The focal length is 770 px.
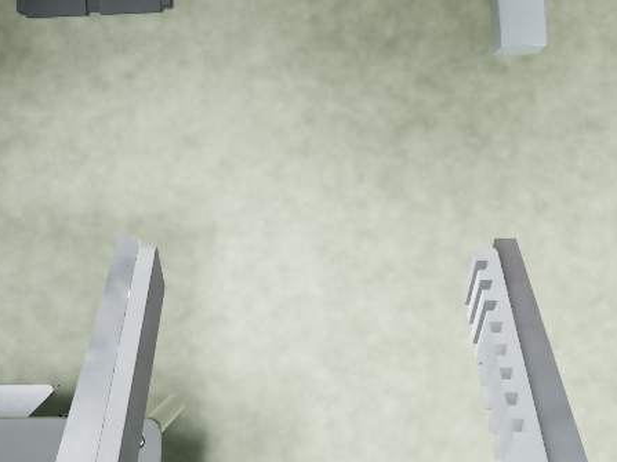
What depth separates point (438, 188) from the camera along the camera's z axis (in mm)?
1011

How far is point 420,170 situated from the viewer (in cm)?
101.2

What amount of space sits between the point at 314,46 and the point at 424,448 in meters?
0.543

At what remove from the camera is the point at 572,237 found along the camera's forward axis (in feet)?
3.304

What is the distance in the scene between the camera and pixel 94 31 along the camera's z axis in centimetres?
102.4

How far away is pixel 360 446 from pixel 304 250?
25.8cm

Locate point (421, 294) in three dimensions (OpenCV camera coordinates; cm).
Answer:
(14.7, 8.1, 100.6)

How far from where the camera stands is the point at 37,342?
1008 millimetres

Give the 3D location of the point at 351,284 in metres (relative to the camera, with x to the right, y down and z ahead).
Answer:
(0.056, 0.069, 1.007)

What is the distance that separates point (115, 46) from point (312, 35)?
26.8 centimetres

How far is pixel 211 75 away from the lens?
102.0 centimetres

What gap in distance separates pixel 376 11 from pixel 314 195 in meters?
0.263

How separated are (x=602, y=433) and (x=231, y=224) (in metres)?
0.543

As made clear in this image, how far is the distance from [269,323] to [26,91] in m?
0.450

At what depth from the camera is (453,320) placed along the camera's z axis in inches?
39.53

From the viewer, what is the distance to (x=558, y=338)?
39.45 inches

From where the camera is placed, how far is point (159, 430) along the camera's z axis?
0.667 m

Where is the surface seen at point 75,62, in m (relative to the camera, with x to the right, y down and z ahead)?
(-0.315, -0.228, 1.022)
